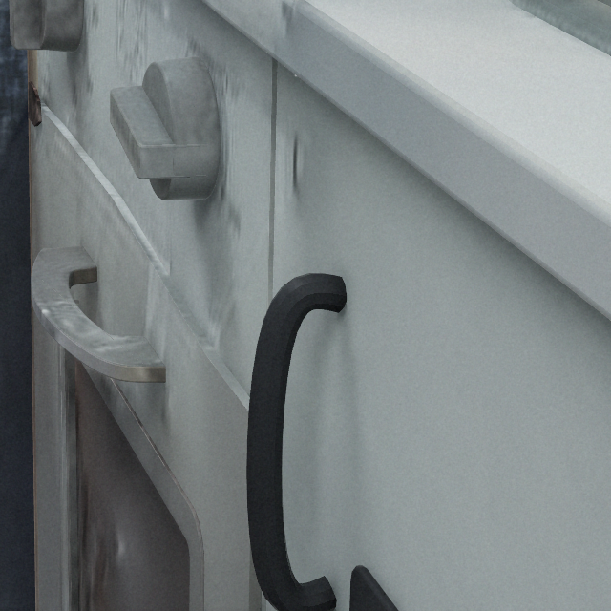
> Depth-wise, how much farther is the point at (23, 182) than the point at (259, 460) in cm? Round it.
48 cm
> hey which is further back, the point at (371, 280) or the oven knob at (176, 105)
the oven knob at (176, 105)
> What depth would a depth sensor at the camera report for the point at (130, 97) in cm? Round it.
62 cm
